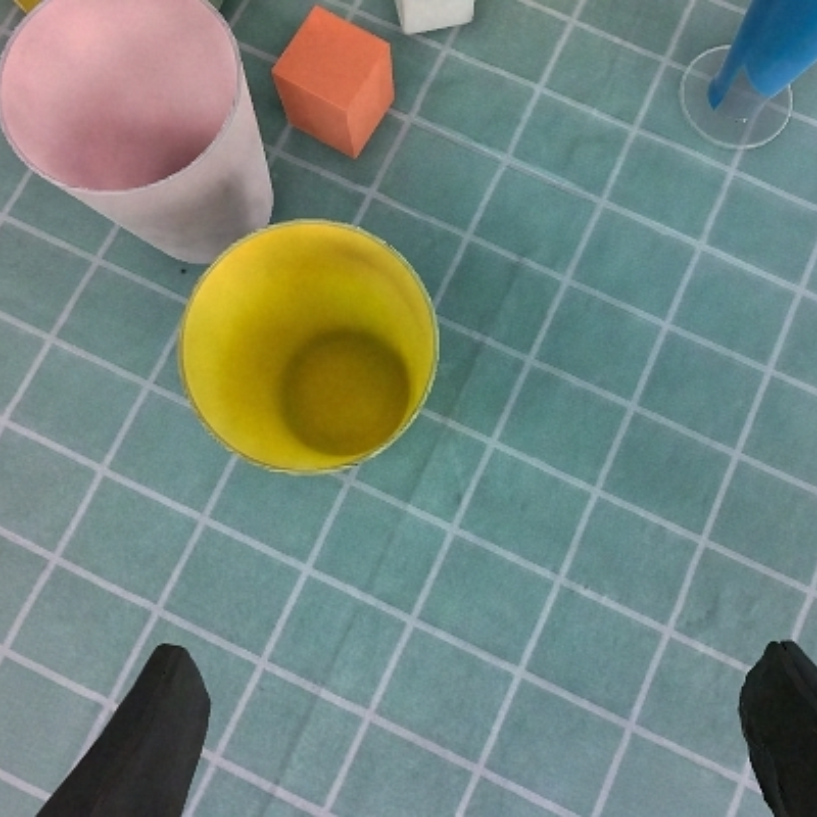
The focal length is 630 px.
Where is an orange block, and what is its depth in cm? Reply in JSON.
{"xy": [338, 80], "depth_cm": 24.9}
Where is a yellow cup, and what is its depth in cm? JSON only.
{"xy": [305, 374], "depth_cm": 26.3}
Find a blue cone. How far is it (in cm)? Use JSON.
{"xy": [748, 111], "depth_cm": 27.8}
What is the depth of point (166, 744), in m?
0.103
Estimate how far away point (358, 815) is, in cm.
24.0
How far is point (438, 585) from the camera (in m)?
0.252
